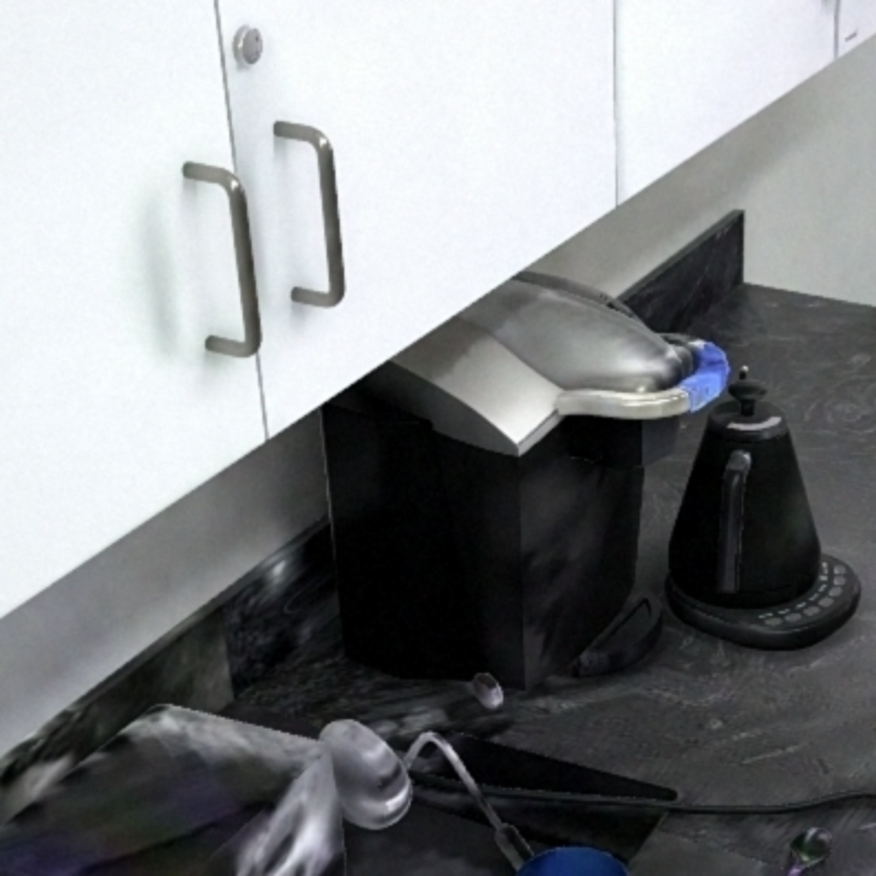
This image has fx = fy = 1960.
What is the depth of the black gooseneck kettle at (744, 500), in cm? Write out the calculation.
Actual size ≈ 15.9 cm
Endpoints: (744, 441), (744, 608)
Size in pixels = 608 − 441 = 167 px
Depth = focal length × actual size ÷ size in pixels = 1960 × 15.9 ÷ 167 = 186.6 cm
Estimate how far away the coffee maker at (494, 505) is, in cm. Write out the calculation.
Actual size ≈ 37.3 cm
Endpoints: (449, 679), (554, 276)
Size in pixels = √((554 − 449)² + (679 − 276)²) = 416 px
Depth = focal length × actual size ÷ size in pixels = 1960 × 37.3 ÷ 416 = 175.7 cm
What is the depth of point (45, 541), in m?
1.03
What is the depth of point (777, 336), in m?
2.45
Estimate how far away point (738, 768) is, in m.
1.67
